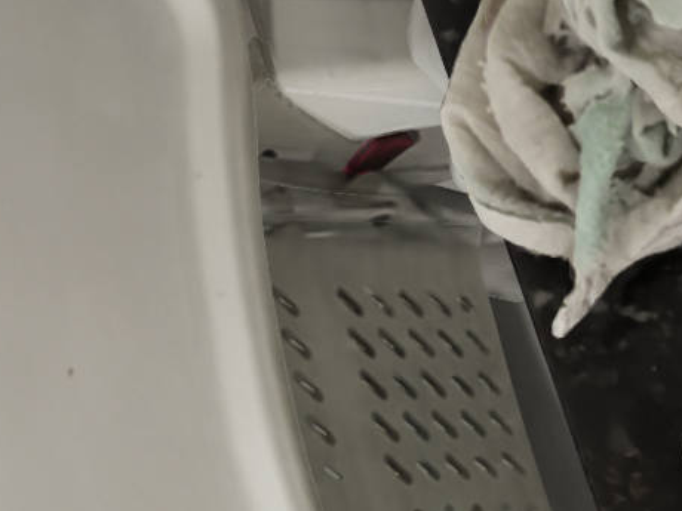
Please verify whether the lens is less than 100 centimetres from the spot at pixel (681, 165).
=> Yes.
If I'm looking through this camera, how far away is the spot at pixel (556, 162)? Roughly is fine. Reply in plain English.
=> 62 centimetres from the camera.
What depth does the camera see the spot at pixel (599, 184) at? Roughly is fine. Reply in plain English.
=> 61 centimetres or so.
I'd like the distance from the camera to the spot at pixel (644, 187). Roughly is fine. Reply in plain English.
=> 62 centimetres, roughly.
